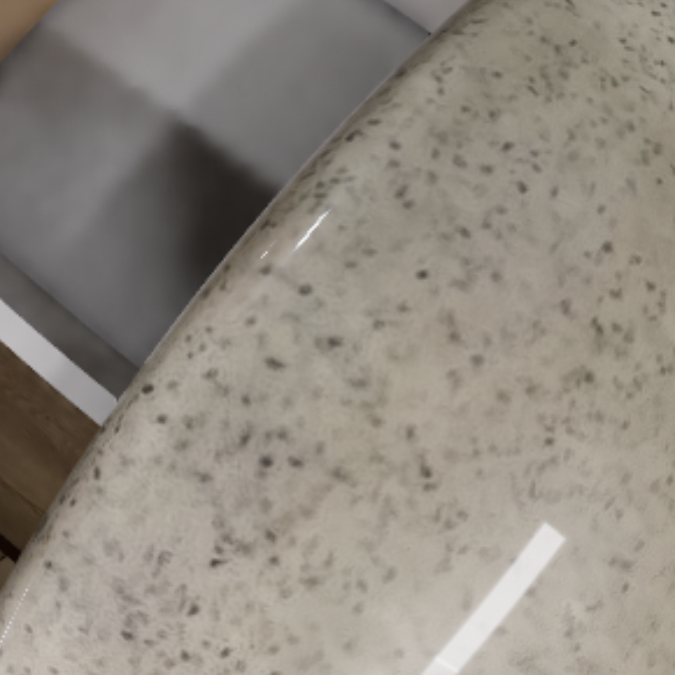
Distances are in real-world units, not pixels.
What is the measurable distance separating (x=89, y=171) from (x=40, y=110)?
5.4cm

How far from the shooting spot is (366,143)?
150 mm

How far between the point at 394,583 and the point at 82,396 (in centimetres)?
13.0

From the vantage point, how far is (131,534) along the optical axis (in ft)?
0.456

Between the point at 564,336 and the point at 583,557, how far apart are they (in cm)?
6.6

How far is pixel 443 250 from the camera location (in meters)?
0.149

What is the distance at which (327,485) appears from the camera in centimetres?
14.4

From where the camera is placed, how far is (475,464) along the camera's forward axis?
14.7cm

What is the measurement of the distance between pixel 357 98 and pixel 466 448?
218 mm

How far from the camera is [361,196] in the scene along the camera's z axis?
0.148m

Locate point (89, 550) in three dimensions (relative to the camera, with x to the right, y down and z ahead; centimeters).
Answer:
(-6.9, 5.6, 13.8)

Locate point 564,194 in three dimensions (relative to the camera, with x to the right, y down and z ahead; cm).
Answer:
(6.5, -4.3, 15.3)

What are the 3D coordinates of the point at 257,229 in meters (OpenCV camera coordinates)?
(-0.022, -0.029, 0.152)

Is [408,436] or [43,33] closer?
[408,436]

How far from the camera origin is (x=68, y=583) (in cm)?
13.7

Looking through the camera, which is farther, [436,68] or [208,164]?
[208,164]

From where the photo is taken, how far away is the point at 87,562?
13.7 centimetres

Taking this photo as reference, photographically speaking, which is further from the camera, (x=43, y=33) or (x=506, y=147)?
(x=43, y=33)

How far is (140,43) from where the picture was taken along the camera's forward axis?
0.286 meters

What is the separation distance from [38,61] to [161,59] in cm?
7.8

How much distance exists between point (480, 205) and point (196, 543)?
0.119 metres
